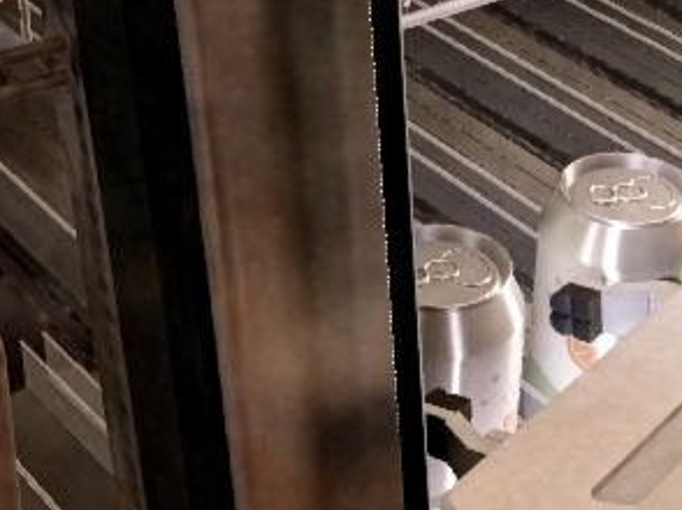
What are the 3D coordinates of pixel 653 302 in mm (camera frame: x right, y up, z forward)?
(114, -17, 602)

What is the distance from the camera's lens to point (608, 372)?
54.8cm

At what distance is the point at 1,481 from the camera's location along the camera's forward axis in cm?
57.8

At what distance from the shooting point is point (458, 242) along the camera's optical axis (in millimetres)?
625

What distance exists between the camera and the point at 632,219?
63.7 cm

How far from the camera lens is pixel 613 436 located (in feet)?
1.694

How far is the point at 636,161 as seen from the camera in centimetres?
67.1

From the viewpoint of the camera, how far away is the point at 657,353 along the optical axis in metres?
0.555

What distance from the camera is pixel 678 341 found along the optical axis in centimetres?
56.0

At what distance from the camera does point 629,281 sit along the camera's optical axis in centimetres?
63.5
